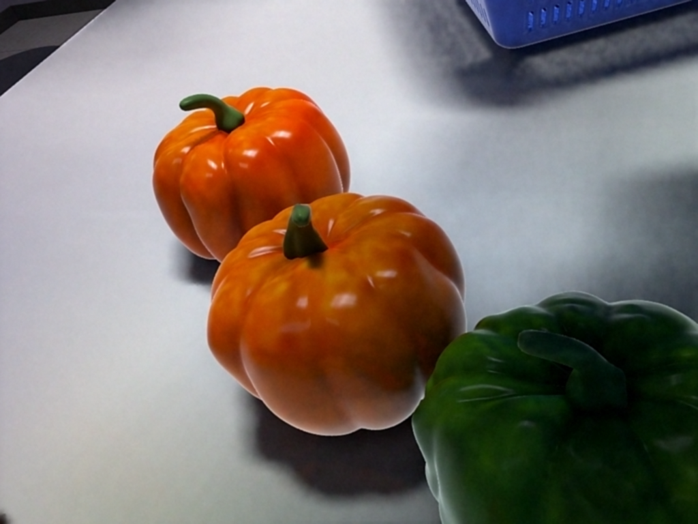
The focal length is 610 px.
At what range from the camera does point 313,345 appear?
16.3cm

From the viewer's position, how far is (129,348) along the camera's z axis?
259 mm

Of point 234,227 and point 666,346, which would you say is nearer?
point 666,346

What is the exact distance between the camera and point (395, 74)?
1.227ft

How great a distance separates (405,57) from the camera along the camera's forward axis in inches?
15.22

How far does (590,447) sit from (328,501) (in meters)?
0.09

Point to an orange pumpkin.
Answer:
[294, 325]

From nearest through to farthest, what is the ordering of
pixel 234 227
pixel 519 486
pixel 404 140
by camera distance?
pixel 519 486 < pixel 234 227 < pixel 404 140

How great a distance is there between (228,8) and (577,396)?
491 millimetres

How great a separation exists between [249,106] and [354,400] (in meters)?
0.15

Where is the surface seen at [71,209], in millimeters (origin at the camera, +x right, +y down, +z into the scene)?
(-159, -30, 351)

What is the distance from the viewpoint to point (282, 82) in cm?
40.2

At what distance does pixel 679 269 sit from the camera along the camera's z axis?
221mm

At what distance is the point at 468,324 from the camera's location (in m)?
0.23

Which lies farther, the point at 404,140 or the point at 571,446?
the point at 404,140

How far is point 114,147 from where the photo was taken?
39.3 centimetres

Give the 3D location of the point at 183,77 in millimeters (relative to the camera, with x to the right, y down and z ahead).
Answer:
(-121, -134, 447)

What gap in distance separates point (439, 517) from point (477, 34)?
306 mm
